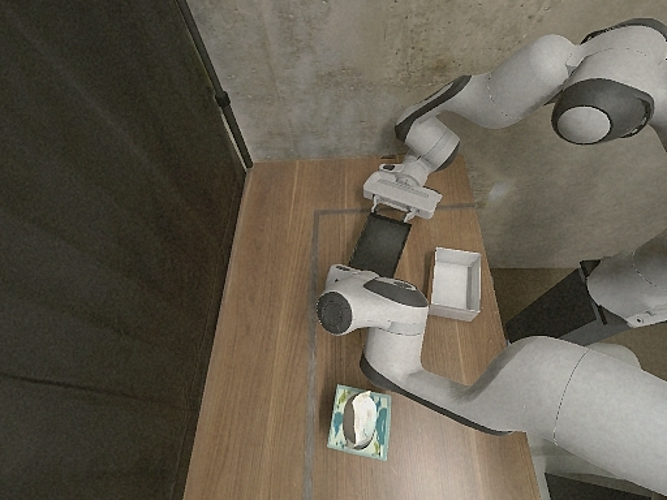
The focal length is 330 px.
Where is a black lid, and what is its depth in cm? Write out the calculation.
Pixel: (388, 236)
Opposite edges: (359, 238), (402, 253)
Size in the image = √((402 − 359)² + (253 − 238)²) = 46 px
Real size ≈ 11.6 cm
Distance = focal length × real size ÷ size in the image = 330 × 11.6 ÷ 46 = 83.2 cm
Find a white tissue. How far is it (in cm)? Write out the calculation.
Pixel: (364, 426)
Opposite edges: (357, 447), (369, 390)
Size in the image = √((369 − 357)² + (447 − 390)²) = 58 px
Real size ≈ 11.3 cm
Distance = focal length × real size ÷ size in the image = 330 × 11.3 ÷ 58 = 64.3 cm
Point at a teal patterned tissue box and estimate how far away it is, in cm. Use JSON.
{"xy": [382, 432], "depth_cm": 61.9}
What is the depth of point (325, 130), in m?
1.048
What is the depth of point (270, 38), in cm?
80.9
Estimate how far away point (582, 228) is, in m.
1.469
